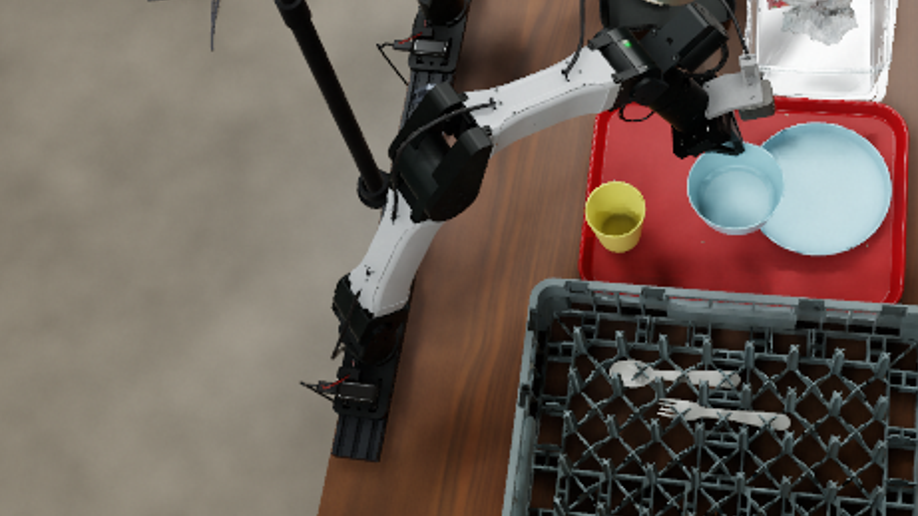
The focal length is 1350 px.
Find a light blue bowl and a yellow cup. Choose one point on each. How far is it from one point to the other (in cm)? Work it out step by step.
Light blue bowl: pixel (745, 202), depth ≈ 169.6 cm
Yellow cup: pixel (612, 218), depth ≈ 178.1 cm
Difference in the image plane ≈ 16.2 cm
Depth difference = 178.1 - 169.6 = 8.5 cm
Distance = √(difference in the image plane² + depth difference²) = √(16.2² + 8.5²) = 18.3 cm
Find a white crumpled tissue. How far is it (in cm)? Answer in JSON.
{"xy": [815, 16], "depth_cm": 181.9}
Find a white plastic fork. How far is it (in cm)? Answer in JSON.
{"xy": [741, 415], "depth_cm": 164.2}
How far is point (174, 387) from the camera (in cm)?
262.7
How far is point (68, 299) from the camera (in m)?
2.73
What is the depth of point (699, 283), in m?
1.73
